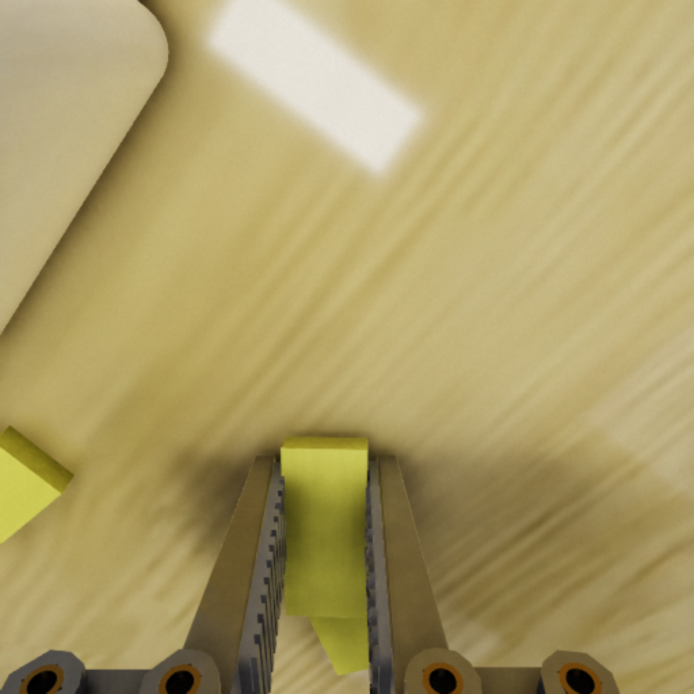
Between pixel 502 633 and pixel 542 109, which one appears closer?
pixel 542 109

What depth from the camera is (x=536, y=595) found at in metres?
0.165

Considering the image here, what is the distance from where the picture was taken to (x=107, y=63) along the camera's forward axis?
0.079m

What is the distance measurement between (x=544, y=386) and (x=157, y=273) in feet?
0.300

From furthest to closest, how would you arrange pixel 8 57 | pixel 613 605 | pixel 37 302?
1. pixel 613 605
2. pixel 37 302
3. pixel 8 57

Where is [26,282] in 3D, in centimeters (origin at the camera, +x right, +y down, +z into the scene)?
(-6.5, -1.3, 11.8)

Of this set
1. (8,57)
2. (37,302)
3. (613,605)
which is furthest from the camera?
(613,605)

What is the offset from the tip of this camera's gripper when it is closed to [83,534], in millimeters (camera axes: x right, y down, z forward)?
(-66, 12, 12)

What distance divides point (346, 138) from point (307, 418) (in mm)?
65

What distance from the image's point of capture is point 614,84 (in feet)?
0.355

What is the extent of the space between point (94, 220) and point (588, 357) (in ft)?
0.368

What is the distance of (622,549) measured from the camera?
157mm

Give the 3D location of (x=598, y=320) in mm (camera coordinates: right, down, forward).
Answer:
(56, -6, 129)

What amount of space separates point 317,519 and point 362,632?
0.046 meters

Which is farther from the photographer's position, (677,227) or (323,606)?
(323,606)

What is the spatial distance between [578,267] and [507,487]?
5.9 cm

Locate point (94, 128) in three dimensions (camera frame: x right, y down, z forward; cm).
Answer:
(-4.0, -3.4, 9.0)

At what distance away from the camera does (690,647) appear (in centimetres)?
17.3

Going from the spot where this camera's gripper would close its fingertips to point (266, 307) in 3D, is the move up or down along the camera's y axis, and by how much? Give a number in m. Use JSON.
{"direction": "up", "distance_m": 0.048}

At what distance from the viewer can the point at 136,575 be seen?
0.163 m

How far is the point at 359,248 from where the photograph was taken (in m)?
0.122

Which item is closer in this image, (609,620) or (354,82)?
(354,82)

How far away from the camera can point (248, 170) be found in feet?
0.379

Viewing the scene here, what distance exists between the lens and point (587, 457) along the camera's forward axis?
14.4 centimetres

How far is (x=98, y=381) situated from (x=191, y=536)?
50 millimetres

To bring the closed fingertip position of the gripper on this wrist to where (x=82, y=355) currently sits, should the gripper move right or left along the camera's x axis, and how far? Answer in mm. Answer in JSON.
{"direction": "left", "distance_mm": 56}

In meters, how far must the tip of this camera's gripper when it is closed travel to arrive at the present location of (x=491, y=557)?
0.051
